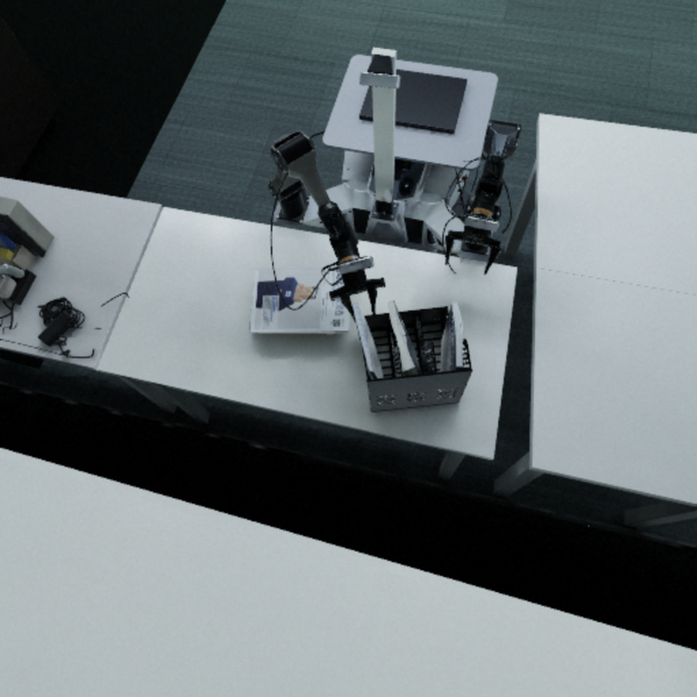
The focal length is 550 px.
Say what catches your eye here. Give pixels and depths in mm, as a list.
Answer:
- power brick [53, 328]: 1629 mm
- black book stand [459, 377]: 1302 mm

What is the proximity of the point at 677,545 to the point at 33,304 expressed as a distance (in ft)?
7.726

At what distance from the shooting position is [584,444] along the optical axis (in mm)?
1441

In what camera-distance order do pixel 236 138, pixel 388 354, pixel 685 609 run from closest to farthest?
pixel 388 354 < pixel 685 609 < pixel 236 138

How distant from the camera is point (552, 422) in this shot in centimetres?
146.8

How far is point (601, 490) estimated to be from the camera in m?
2.107

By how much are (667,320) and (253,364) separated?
1.194m

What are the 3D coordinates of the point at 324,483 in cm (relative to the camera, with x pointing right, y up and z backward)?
(-9.5, -54.3, -218.7)

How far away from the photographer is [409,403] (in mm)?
1469

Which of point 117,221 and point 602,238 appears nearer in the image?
point 602,238

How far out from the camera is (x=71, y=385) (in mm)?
2423

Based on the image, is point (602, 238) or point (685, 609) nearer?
point (602, 238)

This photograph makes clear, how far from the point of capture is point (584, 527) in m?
2.061

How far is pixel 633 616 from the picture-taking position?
1.940 m

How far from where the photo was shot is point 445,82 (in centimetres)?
183.9

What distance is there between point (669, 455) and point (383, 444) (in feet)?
3.524

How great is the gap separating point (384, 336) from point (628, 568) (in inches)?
51.58

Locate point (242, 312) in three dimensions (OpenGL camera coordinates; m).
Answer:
(-0.321, 0.110, -1.658)
